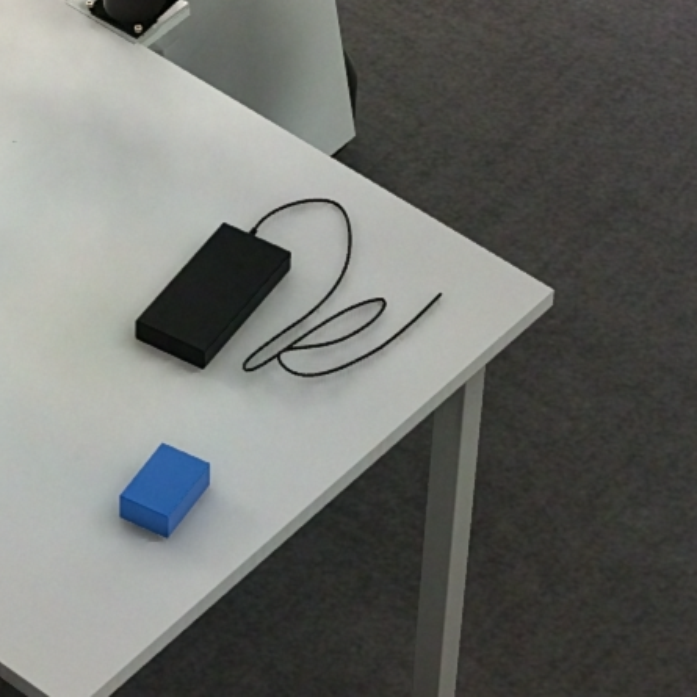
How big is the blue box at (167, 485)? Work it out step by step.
Actual span: about 9.5 cm
Endpoints: (137, 524), (191, 456)
Span in pixels = sqrt((191 - 137)^2 + (524 - 456)^2) = 87 px
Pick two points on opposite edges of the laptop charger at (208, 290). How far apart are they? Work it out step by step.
Actual span: about 9.5 cm
Endpoints: (181, 267), (244, 322)
Span in pixels = sqrt((244 - 181)^2 + (322 - 267)^2) = 84 px
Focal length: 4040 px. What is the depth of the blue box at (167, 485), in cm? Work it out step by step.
Distance from the camera = focal length * actual span / span in pixels = 4040 * 9.5 / 87 = 441.1 cm
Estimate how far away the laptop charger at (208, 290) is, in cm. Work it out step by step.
Distance from the camera = focal length * actual span / span in pixels = 4040 * 9.5 / 84 = 456.9 cm
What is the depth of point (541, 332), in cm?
548.8
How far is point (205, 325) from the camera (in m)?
4.411
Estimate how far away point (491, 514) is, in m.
5.258
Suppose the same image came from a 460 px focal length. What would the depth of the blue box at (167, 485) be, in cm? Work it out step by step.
Distance from the camera = focal length * actual span / span in pixels = 460 * 9.5 / 87 = 50.2 cm
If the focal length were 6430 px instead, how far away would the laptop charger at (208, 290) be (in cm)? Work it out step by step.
Distance from the camera = focal length * actual span / span in pixels = 6430 * 9.5 / 84 = 727.2 cm
